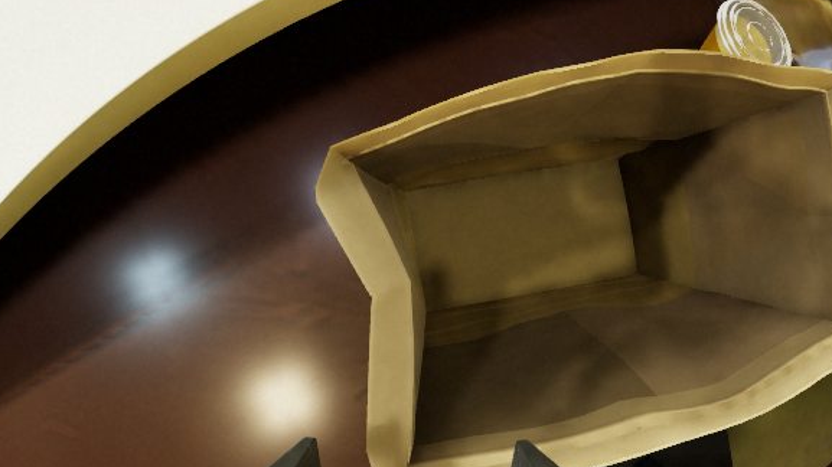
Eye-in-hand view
Seen from the wrist camera, the surface at (718, 79) sits off the gripper axis vertically, at 10.7cm up.
Getting the TCP in line with the surface at (466, 72) takes 4.5cm right and 12.3cm up.
In the gripper's forward direction, the gap from the tips to the brown paper bag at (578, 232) measures 28.8cm.
The forward distance from the fingertips along the approach axis to the surface at (718, 79) is 7.6cm.
Measured against the claw, the brown paper bag lies right.
Measured at the fingertips, my distance to the surface at (313, 263) is 31.3cm.
The surface at (718, 79) is positioned to the gripper's right.
The forward distance from the fingertips along the approach axis to the surface at (466, 72) is 34.2cm.
